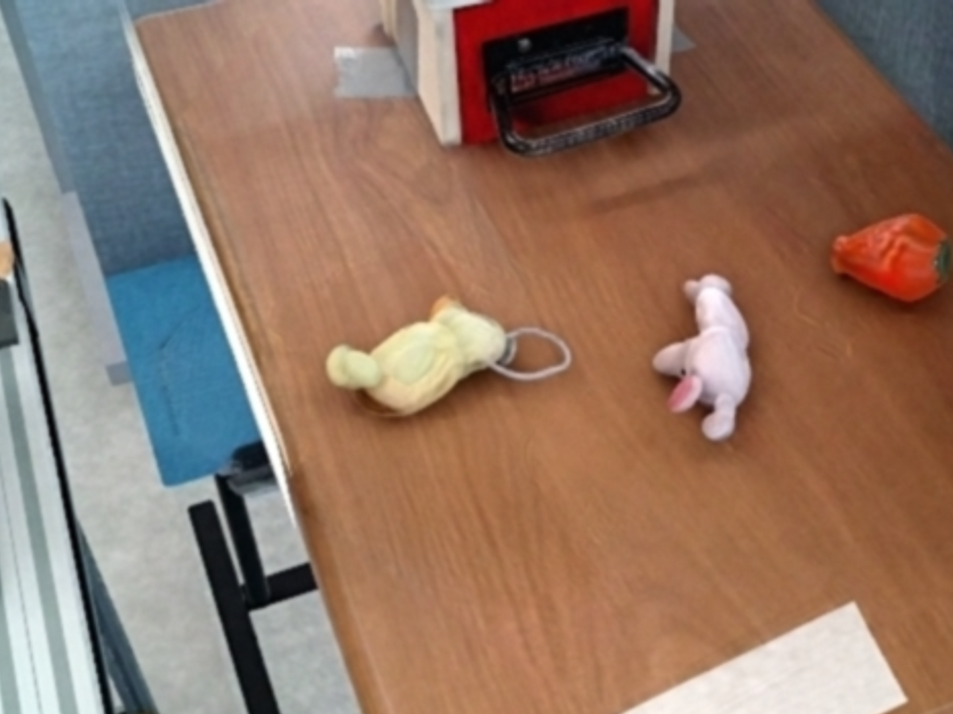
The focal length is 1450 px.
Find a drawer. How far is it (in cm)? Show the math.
Position in the image: (494, 39)
Edges: (457, 83), (661, 69)
Size in pixels = √((661 - 457)² + (83 - 69)²) = 204 px
Physical size ≈ 10.8 cm
Distance from the camera = focal length · physical size / size in pixels = 1450 · 10.8 / 204 = 76.8 cm
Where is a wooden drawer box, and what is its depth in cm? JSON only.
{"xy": [423, 70], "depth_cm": 79.3}
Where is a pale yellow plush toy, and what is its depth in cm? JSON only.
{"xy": [413, 362], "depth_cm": 65.3}
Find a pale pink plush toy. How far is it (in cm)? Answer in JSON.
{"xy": [723, 386], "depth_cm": 65.7}
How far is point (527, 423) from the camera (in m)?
0.67
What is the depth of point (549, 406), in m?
0.67
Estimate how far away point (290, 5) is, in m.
0.88
